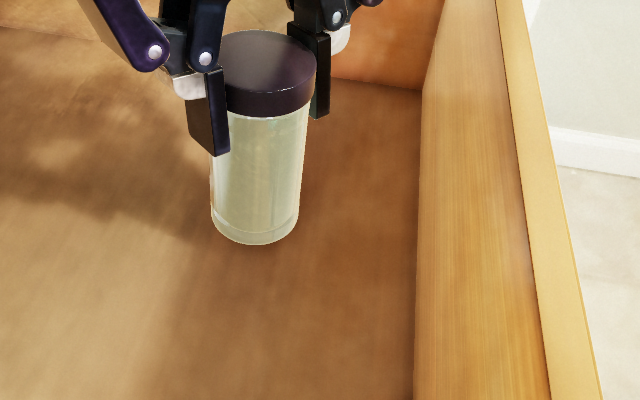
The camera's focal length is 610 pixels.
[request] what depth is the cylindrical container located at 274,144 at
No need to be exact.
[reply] 24 cm
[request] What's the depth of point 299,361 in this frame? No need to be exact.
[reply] 26 cm
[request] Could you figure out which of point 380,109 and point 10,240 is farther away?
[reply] point 380,109
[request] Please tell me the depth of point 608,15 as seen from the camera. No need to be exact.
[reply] 113 cm
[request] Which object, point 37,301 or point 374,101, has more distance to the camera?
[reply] point 374,101
